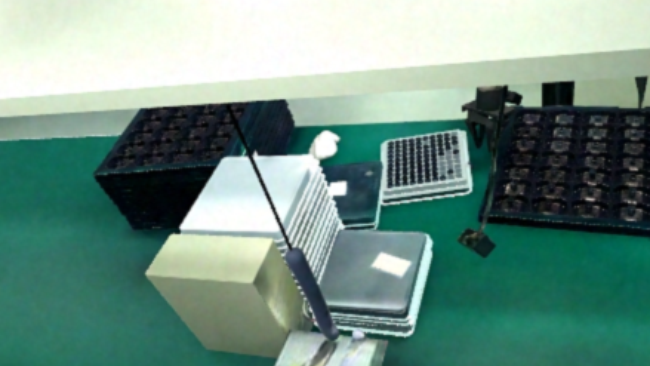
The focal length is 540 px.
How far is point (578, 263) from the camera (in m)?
1.048
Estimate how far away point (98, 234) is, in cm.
145.1
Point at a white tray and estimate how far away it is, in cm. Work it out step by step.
Pixel: (450, 184)
Endpoints: (382, 172), (469, 161)
Size in pixels = √((469 − 382)² + (172 − 161)²) = 88 px
Physical size ≈ 21.2 cm
Distance from the camera = focal length × physical size / size in pixels = 540 × 21.2 / 88 = 130.1 cm
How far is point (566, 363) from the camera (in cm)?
91.4
